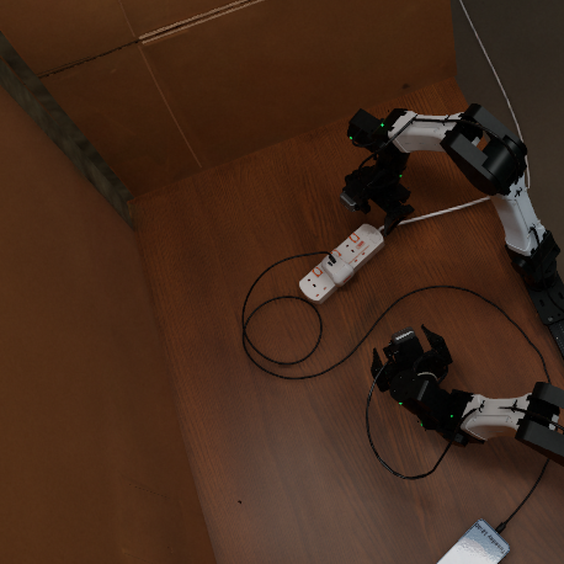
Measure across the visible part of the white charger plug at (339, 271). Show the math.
Real span: about 6.8 cm
Endpoints: (325, 257), (348, 280)
Span in the image = sqrt((348 - 325)^2 + (280 - 257)^2) = 33 px
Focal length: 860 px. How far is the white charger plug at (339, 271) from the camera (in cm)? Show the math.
Distance from the camera = focal length * real span / span in the image = 860 * 6.8 / 33 = 177.2 cm
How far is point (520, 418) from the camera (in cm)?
126.1
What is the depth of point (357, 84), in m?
1.896
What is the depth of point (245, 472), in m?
1.664
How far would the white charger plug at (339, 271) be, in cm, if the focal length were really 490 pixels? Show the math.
Distance from the camera = focal length * real span / span in the image = 490 * 6.8 / 33 = 101.0 cm
